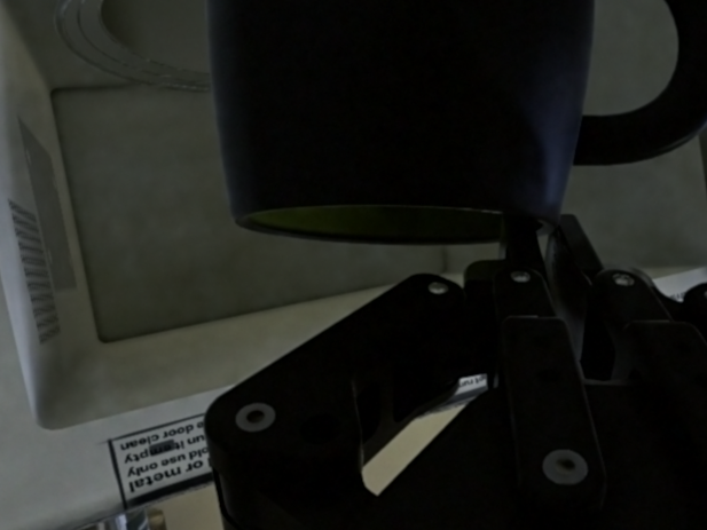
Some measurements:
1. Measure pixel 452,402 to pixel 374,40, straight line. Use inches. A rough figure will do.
7 inches or so.
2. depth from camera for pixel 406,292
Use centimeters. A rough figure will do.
I'd say 12 centimeters.
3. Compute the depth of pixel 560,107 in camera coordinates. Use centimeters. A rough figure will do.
About 13 centimeters from the camera.
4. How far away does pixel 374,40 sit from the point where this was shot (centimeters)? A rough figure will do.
Roughly 12 centimeters.
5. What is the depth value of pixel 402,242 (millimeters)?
Estimated at 203 millimeters.
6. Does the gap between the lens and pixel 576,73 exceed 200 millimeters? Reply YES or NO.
NO
